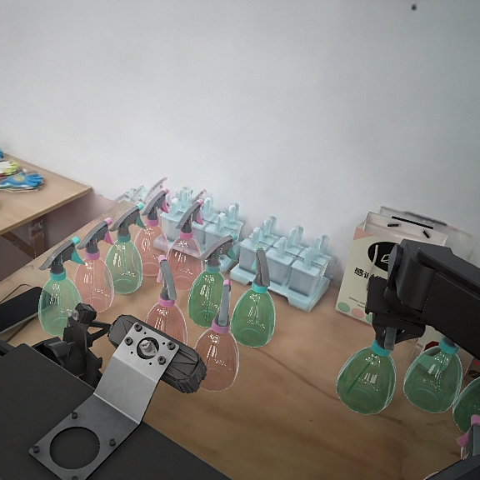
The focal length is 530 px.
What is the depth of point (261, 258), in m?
1.001
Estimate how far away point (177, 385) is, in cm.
46.3
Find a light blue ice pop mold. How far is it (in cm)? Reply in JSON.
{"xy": [302, 274], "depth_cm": 115.4}
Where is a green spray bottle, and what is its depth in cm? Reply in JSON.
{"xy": [256, 322], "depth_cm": 102.0}
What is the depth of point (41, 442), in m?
0.426
